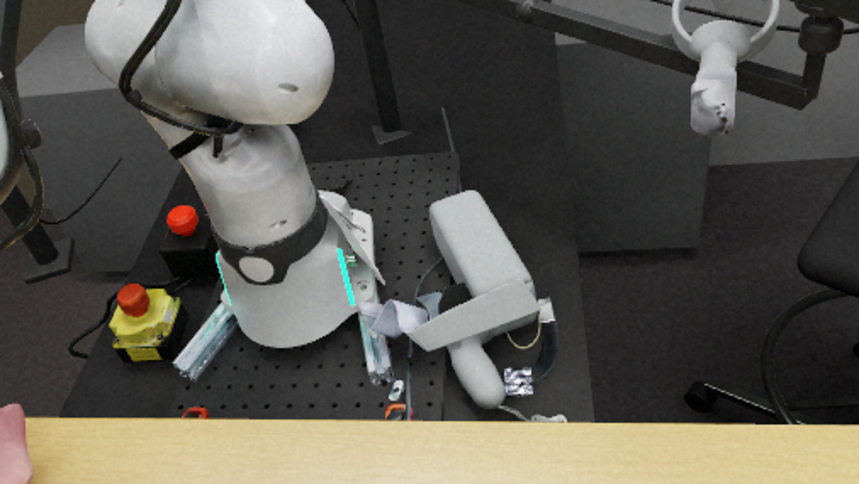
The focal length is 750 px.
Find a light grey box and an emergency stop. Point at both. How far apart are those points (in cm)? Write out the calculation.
Light grey box: at (464, 243), depth ≈ 83.9 cm
Emergency stop: at (158, 333), depth ≈ 89.1 cm
Difference in the image plane ≈ 37.4 cm
Depth difference = 89.1 − 83.9 = 5.2 cm
Straight-line distance = √(difference in the image plane² + depth difference²) = √(37.4² + 5.2²) = 37.8 cm
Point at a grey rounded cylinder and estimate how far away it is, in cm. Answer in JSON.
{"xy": [486, 381], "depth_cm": 74.9}
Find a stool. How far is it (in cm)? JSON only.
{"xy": [844, 248], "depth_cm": 104.6}
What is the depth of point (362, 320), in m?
0.841
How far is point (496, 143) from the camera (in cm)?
109.3
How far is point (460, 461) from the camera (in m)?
0.578
